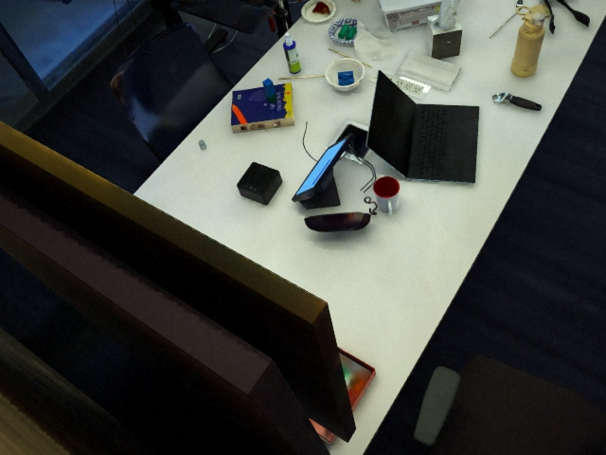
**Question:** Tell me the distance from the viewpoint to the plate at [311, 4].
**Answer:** 8.6 feet

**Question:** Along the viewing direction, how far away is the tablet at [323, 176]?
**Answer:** 6.3 feet

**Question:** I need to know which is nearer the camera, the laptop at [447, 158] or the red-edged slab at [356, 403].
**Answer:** the red-edged slab

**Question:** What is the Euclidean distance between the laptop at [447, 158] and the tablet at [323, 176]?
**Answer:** 1.6 feet

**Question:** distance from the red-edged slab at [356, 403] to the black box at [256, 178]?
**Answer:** 2.8 feet

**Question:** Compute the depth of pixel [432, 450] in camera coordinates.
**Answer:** 6.2 feet

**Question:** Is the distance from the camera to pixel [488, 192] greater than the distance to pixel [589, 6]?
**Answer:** no

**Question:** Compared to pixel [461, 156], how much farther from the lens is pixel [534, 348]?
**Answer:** 1.3 feet

